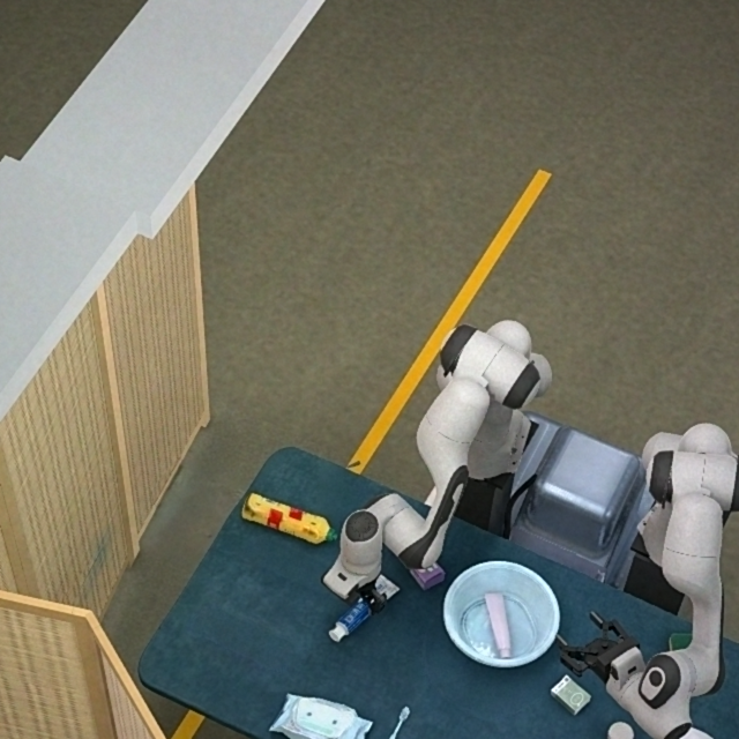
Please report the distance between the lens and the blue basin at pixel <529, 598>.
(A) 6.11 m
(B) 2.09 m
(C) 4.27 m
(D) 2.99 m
(C)
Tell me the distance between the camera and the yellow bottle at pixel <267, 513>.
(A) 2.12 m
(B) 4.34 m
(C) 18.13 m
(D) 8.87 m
(B)
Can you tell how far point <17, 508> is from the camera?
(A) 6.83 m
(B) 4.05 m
(B)
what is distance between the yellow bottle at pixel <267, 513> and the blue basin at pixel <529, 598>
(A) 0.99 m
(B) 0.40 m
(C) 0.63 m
(C)
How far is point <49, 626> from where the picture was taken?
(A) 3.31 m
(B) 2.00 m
(A)
